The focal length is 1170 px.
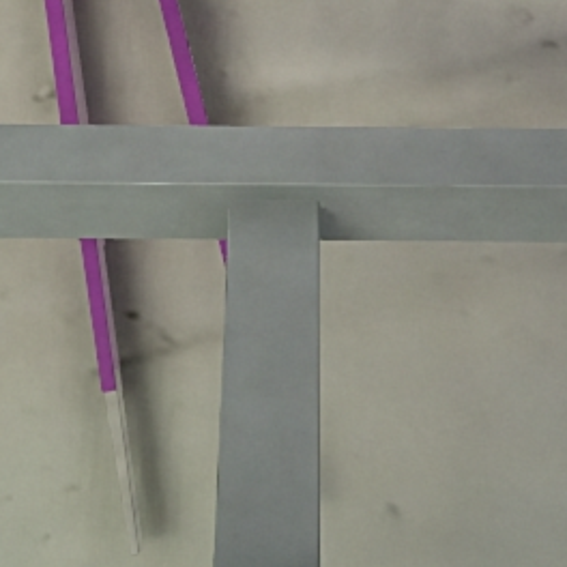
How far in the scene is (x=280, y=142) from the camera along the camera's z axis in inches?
4.58

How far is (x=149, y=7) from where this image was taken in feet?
0.768

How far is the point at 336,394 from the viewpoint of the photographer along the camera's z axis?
223 millimetres

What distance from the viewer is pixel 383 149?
11.6 cm

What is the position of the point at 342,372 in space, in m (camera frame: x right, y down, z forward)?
(0.011, 0.016, 0.224)

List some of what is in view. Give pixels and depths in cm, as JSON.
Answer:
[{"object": "fork", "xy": [303, 192], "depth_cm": 11.5}]

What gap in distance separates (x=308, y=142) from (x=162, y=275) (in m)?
0.114

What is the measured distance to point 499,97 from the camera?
0.231m

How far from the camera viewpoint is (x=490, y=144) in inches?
4.56

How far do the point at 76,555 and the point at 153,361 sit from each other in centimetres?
3.7

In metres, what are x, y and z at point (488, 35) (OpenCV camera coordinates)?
(0.041, -0.050, 0.233)

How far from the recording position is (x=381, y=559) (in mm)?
219

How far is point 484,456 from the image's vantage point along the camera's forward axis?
0.727ft
